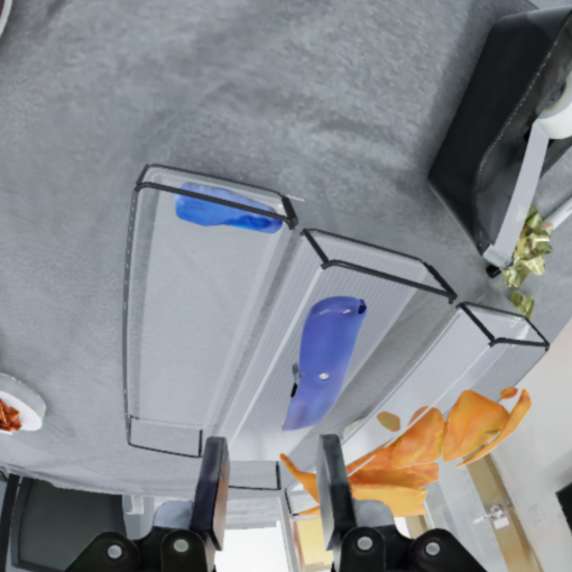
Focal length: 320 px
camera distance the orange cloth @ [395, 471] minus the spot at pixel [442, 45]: 6.8 cm
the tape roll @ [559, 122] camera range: 10.5 cm
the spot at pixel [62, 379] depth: 23.4 cm
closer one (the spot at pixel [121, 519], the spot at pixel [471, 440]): the spot at pixel [471, 440]
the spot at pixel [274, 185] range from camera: 16.8 cm
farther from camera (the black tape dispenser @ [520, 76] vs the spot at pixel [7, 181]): the spot at pixel [7, 181]
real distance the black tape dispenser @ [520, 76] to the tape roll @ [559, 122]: 2.9 cm
